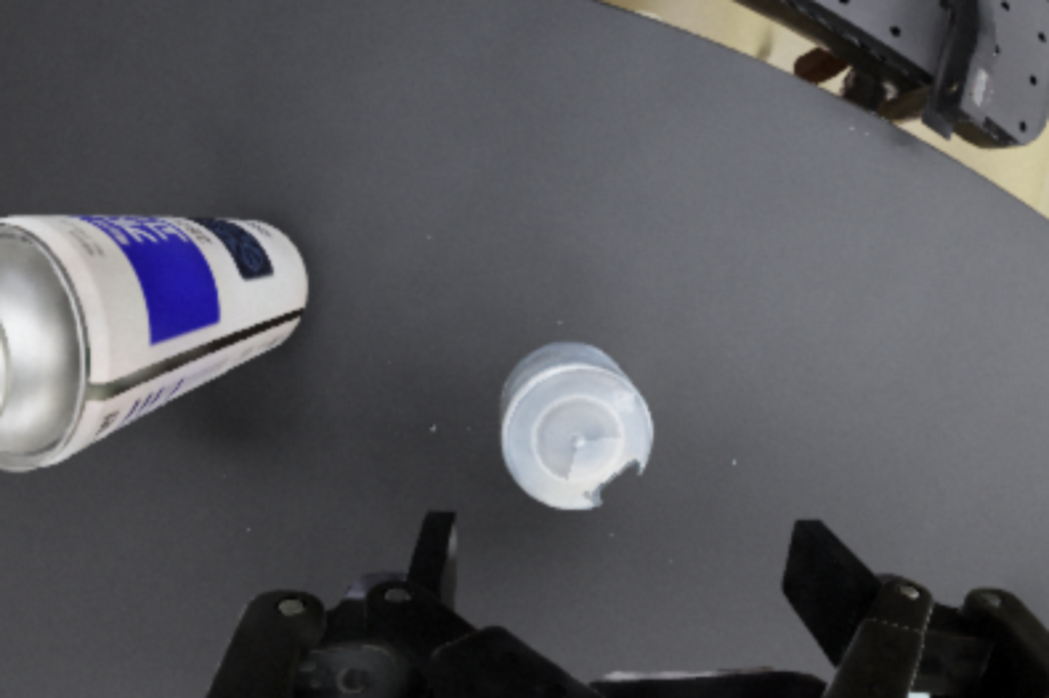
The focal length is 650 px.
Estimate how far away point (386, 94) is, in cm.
25.4
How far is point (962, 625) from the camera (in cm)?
10.7
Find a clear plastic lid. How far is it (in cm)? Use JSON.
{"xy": [566, 428], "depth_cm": 24.4}
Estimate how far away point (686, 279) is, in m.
0.281
